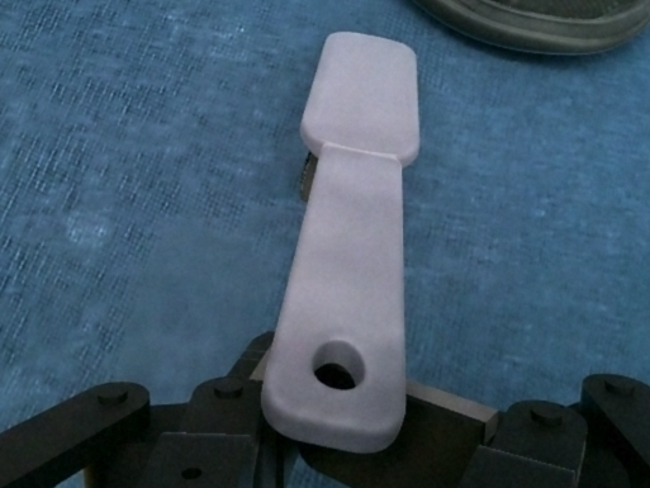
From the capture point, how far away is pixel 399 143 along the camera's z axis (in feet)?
0.659

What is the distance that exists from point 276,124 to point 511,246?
112 mm

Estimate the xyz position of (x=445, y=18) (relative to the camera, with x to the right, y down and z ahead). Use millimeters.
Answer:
(54, -101, 295)

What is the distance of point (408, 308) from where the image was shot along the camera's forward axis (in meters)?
0.269

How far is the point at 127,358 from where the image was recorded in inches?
10.04

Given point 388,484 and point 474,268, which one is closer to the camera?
point 388,484

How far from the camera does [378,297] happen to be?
0.125 metres

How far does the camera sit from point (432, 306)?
27.1cm

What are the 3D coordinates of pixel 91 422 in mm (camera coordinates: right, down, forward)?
(-36, 28, 102)

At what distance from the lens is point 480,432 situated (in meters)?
0.107

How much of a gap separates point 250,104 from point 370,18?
0.071 m

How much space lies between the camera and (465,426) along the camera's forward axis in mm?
108

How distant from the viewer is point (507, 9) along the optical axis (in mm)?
281

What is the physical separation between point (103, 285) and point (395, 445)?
17.6 centimetres

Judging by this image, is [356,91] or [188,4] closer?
[356,91]

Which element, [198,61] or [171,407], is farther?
[198,61]

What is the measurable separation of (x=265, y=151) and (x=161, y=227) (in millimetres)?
54
